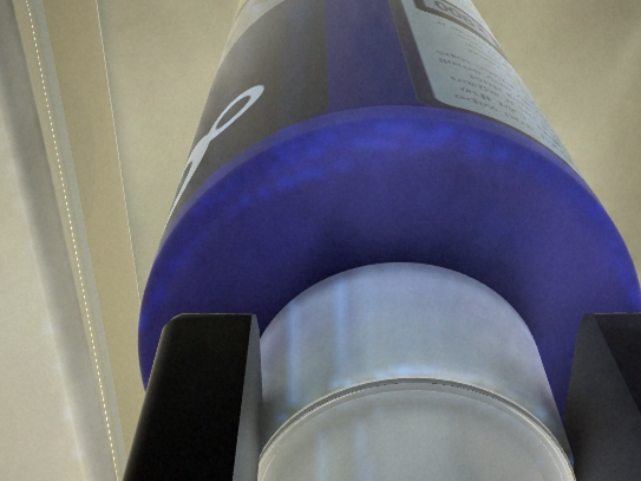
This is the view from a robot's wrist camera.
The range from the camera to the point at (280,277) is 0.083 m.
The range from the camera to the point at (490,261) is 0.082 m.
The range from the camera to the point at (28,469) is 0.213 m.
